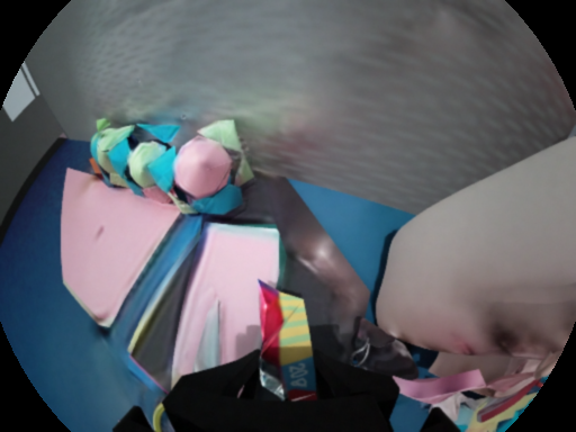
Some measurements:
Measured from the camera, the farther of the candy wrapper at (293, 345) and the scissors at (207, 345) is the scissors.
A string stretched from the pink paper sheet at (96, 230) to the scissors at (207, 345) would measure 0.266 meters.
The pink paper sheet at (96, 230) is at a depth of 0.242 meters.
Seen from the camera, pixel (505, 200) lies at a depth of 0.074 meters.
